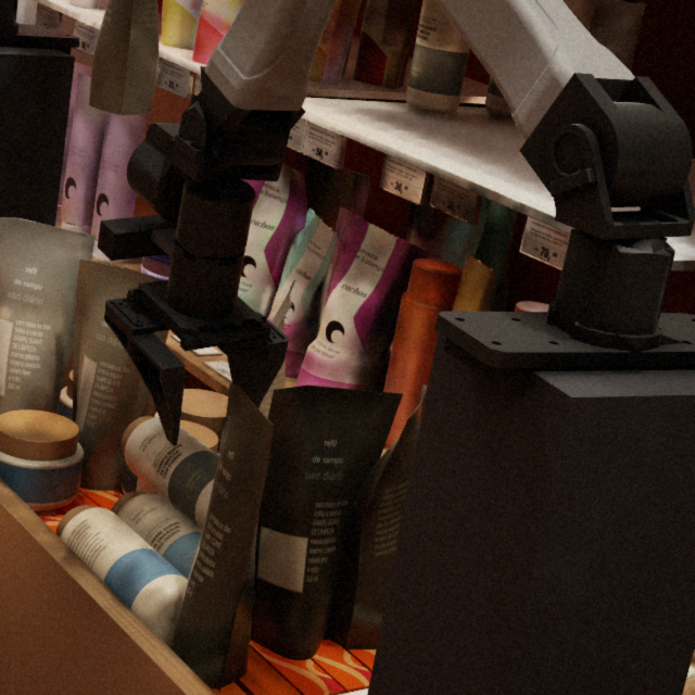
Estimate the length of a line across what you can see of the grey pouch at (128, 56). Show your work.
True size ≈ 5.9 cm
Edges: (93, 53), (158, 60)
Apparent size = √((158 − 93)² + (60 − 53)²) = 65 px
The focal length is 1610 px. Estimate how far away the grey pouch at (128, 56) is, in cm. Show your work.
Depth = focal length × true size ÷ apparent size = 1610 × 5.9 ÷ 65 = 146.1 cm
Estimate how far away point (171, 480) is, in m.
1.35
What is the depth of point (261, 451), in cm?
113.8
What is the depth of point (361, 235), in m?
1.61
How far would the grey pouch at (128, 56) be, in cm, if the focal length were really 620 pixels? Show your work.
Depth = focal length × true size ÷ apparent size = 620 × 5.9 ÷ 65 = 56.3 cm
